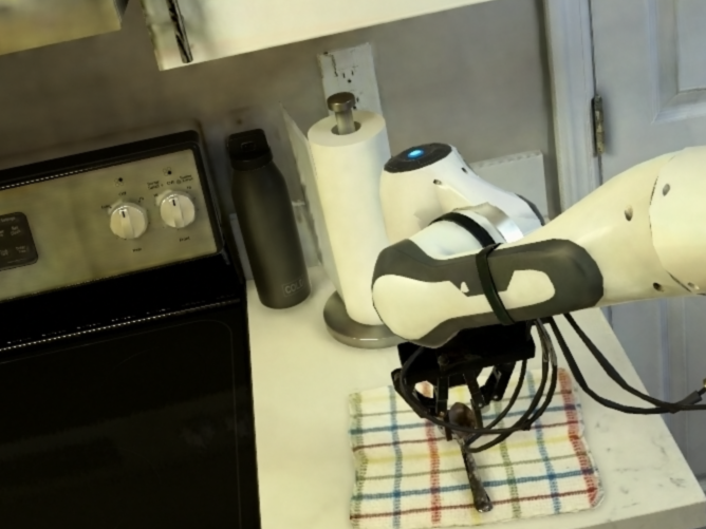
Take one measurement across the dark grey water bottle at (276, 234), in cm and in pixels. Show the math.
Real size ≈ 8.0 cm
Edge pixels: (244, 242), (297, 229)
Apparent size = √((297 - 244)² + (242 - 229)²) = 55 px
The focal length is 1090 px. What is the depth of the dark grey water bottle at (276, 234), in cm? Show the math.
Distance from the camera = focal length · real size / apparent size = 1090 · 8.0 / 55 = 158.5 cm
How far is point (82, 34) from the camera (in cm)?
109.1
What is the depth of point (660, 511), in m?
1.167
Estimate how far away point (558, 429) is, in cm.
129.4
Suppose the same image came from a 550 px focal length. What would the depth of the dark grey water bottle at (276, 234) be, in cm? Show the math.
Distance from the camera = focal length · real size / apparent size = 550 · 8.0 / 55 = 80.0 cm
